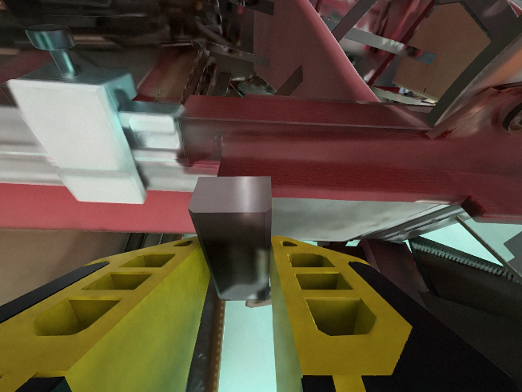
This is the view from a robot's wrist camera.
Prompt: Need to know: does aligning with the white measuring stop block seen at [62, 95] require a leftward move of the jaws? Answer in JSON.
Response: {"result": true}

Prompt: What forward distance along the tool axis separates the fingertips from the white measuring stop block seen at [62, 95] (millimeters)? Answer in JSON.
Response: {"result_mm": 48}

